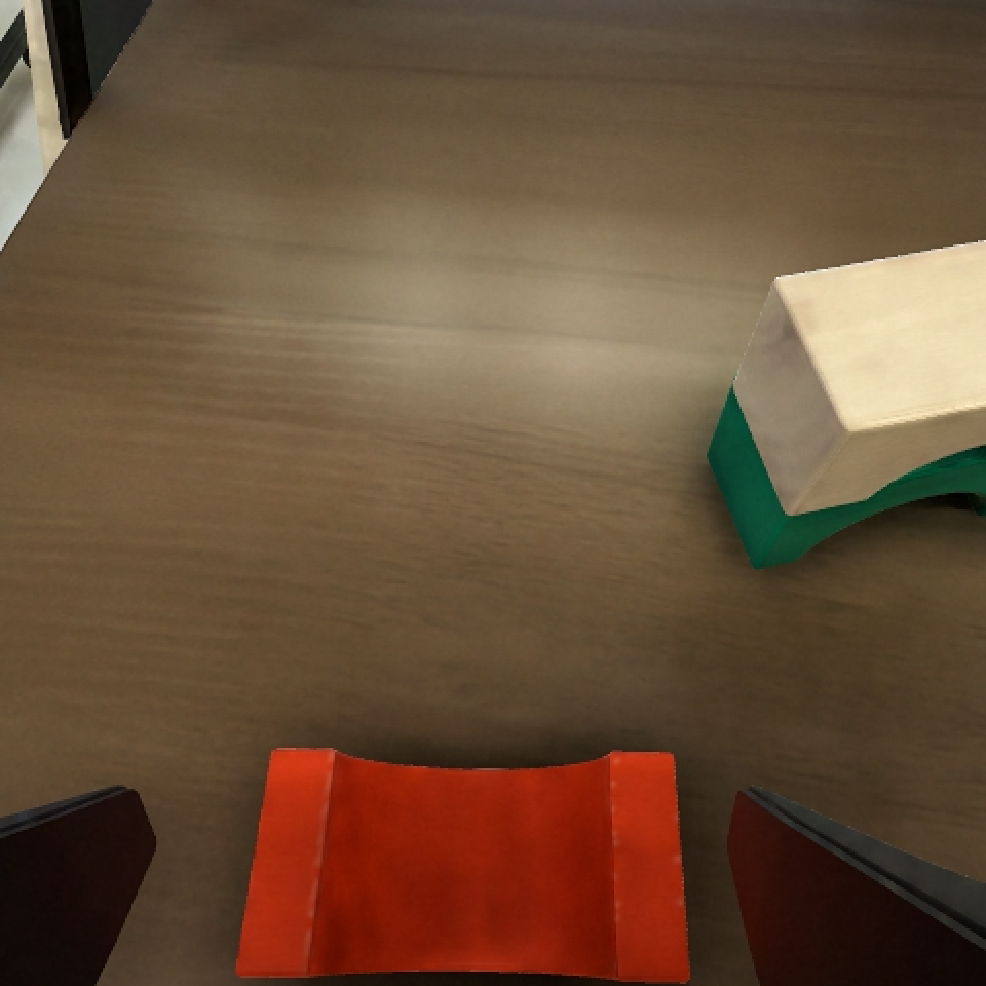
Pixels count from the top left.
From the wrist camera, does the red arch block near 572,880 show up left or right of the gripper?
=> right
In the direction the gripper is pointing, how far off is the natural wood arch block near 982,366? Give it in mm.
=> approximately 42 millimetres
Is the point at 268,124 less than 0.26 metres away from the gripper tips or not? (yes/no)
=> yes
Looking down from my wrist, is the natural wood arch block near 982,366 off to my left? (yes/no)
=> no
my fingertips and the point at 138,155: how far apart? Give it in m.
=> approximately 0.209 metres
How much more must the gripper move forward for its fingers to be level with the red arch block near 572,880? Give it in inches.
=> approximately 0.3 inches
